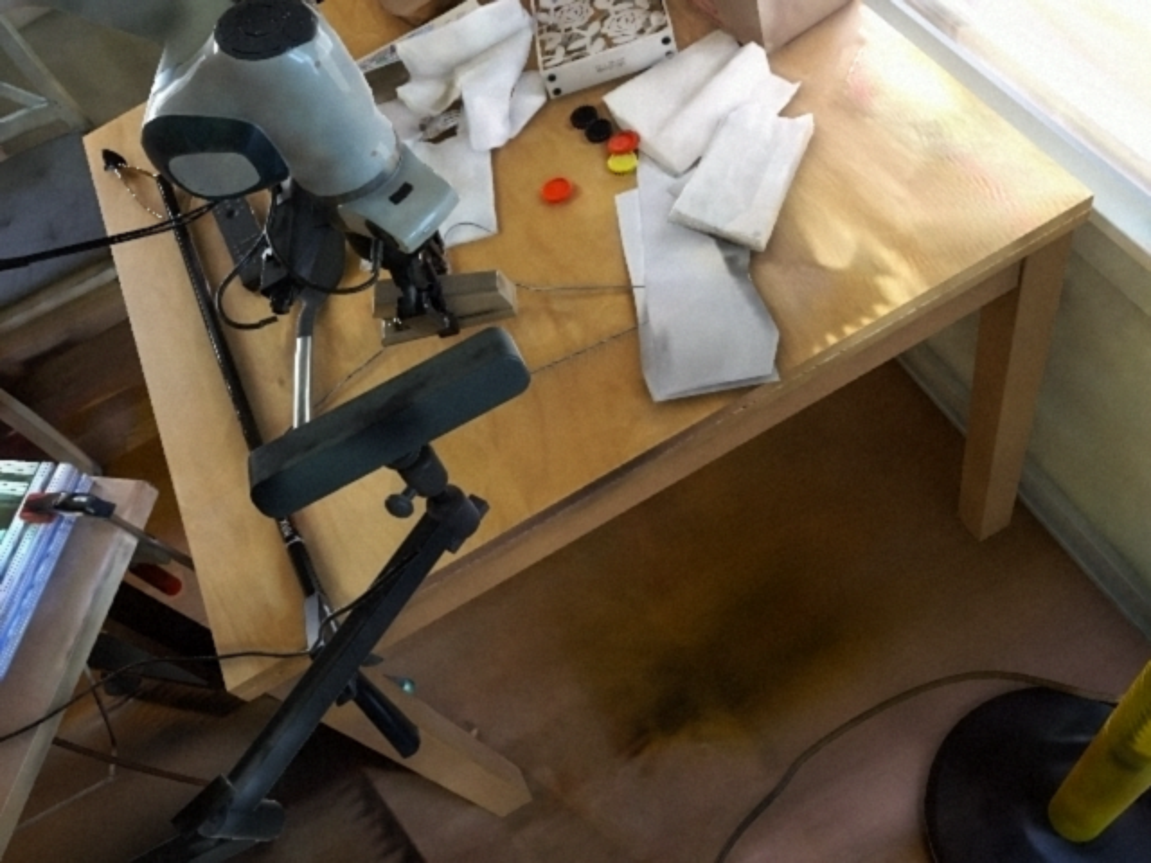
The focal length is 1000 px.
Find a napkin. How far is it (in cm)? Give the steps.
Location: (687, 99)
Edges: (636, 140), (765, 54)
Span in the image = √((765 - 636)² + (140 - 54)²) = 155 px
Actual span ≈ 16.6 cm
Distance from the camera = focal length × actual span / span in the image = 1000 × 16.6 / 155 = 107.1 cm
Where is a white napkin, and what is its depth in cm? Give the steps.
Location: (439, 58)
Edges: (440, 26), (493, 147)
Span in the image = √((493 - 440)² + (147 - 26)²) = 132 px
Actual span ≈ 15.5 cm
Distance from the camera = focal length × actual span / span in the image = 1000 × 15.5 / 132 = 117.4 cm
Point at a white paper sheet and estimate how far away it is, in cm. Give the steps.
Location: (682, 319)
Edges: (631, 278), (749, 258)
Span in the image = √((749 - 631)² + (278 - 258)²) = 120 px
Actual span ≈ 11.7 cm
Distance from the camera = focal length × actual span / span in the image = 1000 × 11.7 / 120 = 97.5 cm
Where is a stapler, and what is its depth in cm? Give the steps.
Location: (490, 286)
Edges: (474, 271), (484, 323)
Span in the image = √((484 - 474)² + (323 - 271)²) = 53 px
Actual span ≈ 5.1 cm
Distance from the camera = focal length × actual span / span in the image = 1000 × 5.1 / 53 = 96.2 cm
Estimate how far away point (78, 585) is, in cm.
96.8
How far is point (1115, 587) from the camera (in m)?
1.416
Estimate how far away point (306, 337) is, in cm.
105.6
